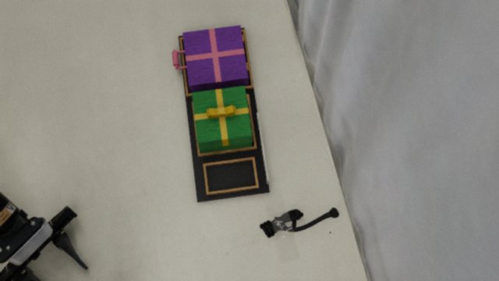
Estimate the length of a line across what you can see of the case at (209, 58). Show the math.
Actual span ≈ 12.6 cm
Edge pixels: (173, 64), (244, 54)
Span in the image = √((244 − 173)² + (64 − 54)²) = 72 px
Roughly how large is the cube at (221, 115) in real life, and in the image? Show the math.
Actual span ≈ 9.5 cm
Edge pixels: (218, 89), (225, 145)
Span in the image = √((225 − 218)² + (145 − 89)²) = 56 px
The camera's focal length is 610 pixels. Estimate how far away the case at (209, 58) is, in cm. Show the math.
Depth = focal length × actual span ÷ span in the image = 610 × 12.6 ÷ 72 = 106.8 cm
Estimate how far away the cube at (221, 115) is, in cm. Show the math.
Depth = focal length × actual span ÷ span in the image = 610 × 9.5 ÷ 56 = 103.5 cm
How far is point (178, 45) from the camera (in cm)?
111.6
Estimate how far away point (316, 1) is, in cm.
93.7
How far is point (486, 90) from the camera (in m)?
0.456
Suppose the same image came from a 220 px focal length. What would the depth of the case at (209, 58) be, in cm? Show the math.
Depth = focal length × actual span ÷ span in the image = 220 × 12.6 ÷ 72 = 38.5 cm
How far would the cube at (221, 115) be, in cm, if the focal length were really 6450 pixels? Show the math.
Depth = focal length × actual span ÷ span in the image = 6450 × 9.5 ÷ 56 = 1094.2 cm
